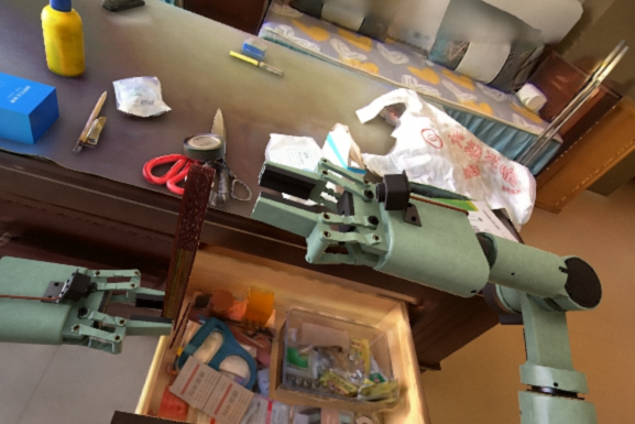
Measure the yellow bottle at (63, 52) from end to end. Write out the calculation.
Actual size ≈ 10.1 cm
Opposite edges: (61, 12), (65, 75)
Apparent size = √((65 - 61)² + (75 - 12)²) = 63 px
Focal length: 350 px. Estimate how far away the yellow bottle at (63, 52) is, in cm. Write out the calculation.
Distance from the camera = focal length × actual size / apparent size = 350 × 10.1 / 63 = 56.1 cm
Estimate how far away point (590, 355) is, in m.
1.32
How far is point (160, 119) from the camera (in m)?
0.62
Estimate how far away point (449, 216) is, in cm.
34.0
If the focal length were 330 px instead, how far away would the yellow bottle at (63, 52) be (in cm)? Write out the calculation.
Distance from the camera = focal length × actual size / apparent size = 330 × 10.1 / 63 = 52.9 cm
